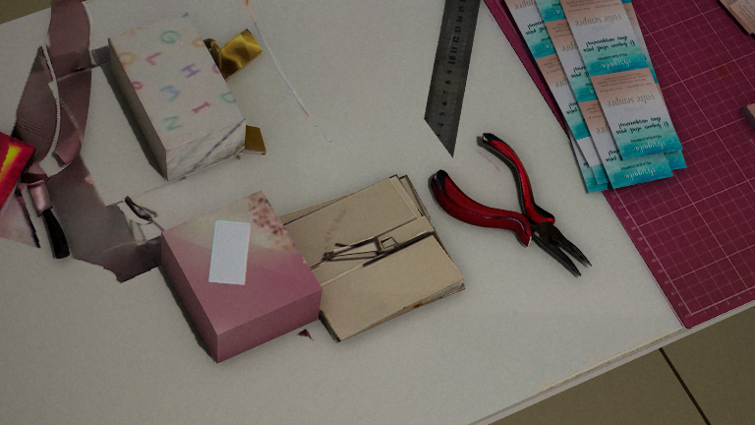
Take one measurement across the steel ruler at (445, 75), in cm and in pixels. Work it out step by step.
True span ~ 2.8 cm
Opposite edges: (432, 73), (466, 79)
Span in the image = sqrt((466 - 432)**2 + (79 - 73)**2) = 35 px
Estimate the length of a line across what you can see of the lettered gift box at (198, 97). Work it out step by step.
True span ~ 11.8 cm
Opposite edges: (173, 15), (218, 162)
Span in the image = sqrt((218 - 173)**2 + (162 - 15)**2) = 154 px
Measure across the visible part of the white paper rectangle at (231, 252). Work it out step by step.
True span ~ 2.5 cm
Opposite edges: (212, 250), (247, 254)
Span in the image = sqrt((247 - 212)**2 + (254 - 250)**2) = 35 px
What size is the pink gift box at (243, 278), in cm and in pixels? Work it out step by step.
True span ~ 10.2 cm
Opposite edges: (207, 213), (276, 337)
Span in the image = sqrt((276 - 207)**2 + (337 - 213)**2) = 142 px
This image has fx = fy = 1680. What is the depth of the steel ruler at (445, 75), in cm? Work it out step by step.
Depth = focal length * true span / span in the image = 1680 * 2.8 / 35 = 134.4 cm
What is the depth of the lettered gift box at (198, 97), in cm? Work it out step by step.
Depth = focal length * true span / span in the image = 1680 * 11.8 / 154 = 128.7 cm
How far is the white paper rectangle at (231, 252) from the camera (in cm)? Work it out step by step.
Depth = focal length * true span / span in the image = 1680 * 2.5 / 35 = 120.0 cm
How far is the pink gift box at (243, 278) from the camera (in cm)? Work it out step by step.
Depth = focal length * true span / span in the image = 1680 * 10.2 / 142 = 120.7 cm
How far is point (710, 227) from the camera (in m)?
1.28
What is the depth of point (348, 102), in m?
1.32
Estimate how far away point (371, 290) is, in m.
1.22
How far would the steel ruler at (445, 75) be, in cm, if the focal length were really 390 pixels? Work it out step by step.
Depth = focal length * true span / span in the image = 390 * 2.8 / 35 = 31.2 cm
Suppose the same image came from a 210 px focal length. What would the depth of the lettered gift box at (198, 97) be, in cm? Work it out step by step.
Depth = focal length * true span / span in the image = 210 * 11.8 / 154 = 16.1 cm
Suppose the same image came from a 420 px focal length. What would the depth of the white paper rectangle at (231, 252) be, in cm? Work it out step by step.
Depth = focal length * true span / span in the image = 420 * 2.5 / 35 = 30.0 cm
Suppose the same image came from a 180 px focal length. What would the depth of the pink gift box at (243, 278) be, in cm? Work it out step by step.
Depth = focal length * true span / span in the image = 180 * 10.2 / 142 = 12.9 cm
